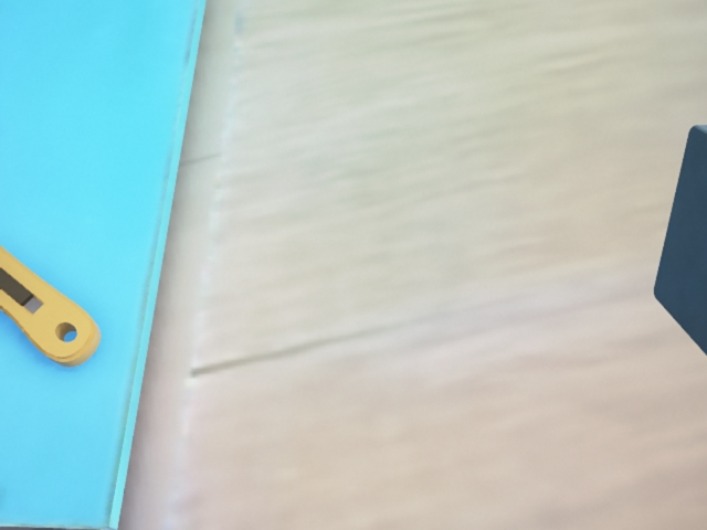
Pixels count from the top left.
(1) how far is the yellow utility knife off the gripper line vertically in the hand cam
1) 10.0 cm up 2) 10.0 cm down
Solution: 2
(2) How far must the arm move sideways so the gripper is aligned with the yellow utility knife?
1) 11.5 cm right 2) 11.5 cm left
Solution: 2
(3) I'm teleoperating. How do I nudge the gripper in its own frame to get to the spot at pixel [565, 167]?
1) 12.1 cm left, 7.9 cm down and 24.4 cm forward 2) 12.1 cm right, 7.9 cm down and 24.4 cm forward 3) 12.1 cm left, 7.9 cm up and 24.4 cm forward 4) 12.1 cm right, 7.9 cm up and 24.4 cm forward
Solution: 2
